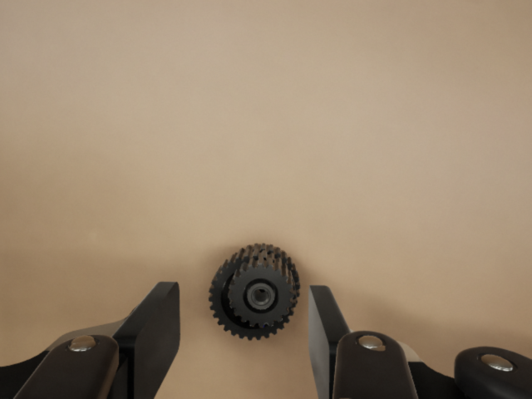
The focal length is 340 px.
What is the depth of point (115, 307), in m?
0.147
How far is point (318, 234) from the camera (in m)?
0.143
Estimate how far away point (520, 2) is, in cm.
13.5
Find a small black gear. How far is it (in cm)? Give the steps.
Location: (248, 276)
Endpoints: (230, 288), (294, 295)
Span in pixels = √((294 − 230)² + (295 − 288)²) = 64 px
Physical span ≈ 2.2 cm
Distance = focal length × physical span ÷ span in pixels = 340 × 2.2 ÷ 64 = 11.7 cm
